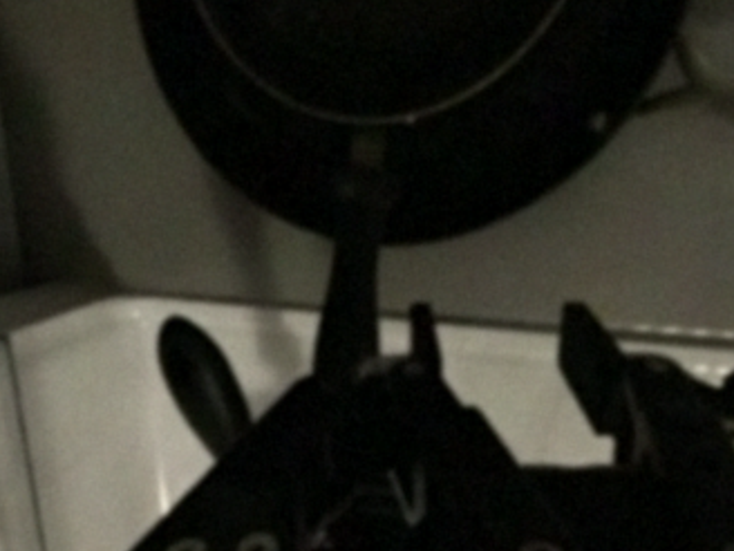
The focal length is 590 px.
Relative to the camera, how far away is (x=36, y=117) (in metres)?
0.40

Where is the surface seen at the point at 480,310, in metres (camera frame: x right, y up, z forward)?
(0.064, -0.020, 0.328)

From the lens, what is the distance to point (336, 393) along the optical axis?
0.388ft

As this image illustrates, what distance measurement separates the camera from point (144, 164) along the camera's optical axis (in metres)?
0.38

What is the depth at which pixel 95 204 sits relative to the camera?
0.40 m

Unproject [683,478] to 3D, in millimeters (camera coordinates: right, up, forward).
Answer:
(47, -30, 86)

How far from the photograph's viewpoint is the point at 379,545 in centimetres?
34.8

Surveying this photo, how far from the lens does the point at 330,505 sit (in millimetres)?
120

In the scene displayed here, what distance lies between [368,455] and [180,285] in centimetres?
30.0

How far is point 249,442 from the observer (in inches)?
4.09

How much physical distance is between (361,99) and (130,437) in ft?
0.96

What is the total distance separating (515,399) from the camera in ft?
1.11

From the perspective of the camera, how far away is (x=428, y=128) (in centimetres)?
31.0

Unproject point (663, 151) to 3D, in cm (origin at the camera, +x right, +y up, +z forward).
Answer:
(14.2, 5.9, 28.0)
